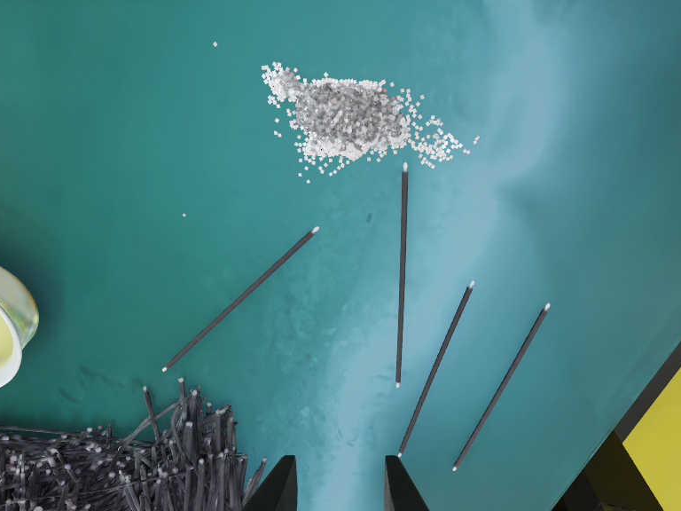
How far off is the thin dark rod at pixel (x=398, y=353) from the point at (x=409, y=92)? Give it in inches. A rough figure will do. Digits only. -> 4
Find the depth of the thin dark rod at pixel (x=398, y=353). Give it in inches. A rough figure will do. Digits only. -> 7
Please tell me the depth of the point at (x=395, y=137) as seen from the camera. Give it in inches. A rough figure will do. Digits only. -> 6
Could you tell me how far apart the point at (x=144, y=491) and the point at (x=395, y=137) really are? Give it in inches. A rough figure will do. Digits only. -> 8
Say which is nearer to the lens: the point at (x=73, y=496) or the point at (x=612, y=507). -> point at (x=73, y=496)
camera to the point at (x=144, y=491) distance pls
Give it in inches. A rough figure will do. Digits only. -> 8
Can you tell how far the point at (x=288, y=89) is from the camera? Give it in inches. A rough figure will do. Digits only. -> 6
Pick the nearer of the point at (x=409, y=92) and the point at (x=187, y=411). -> point at (x=409, y=92)
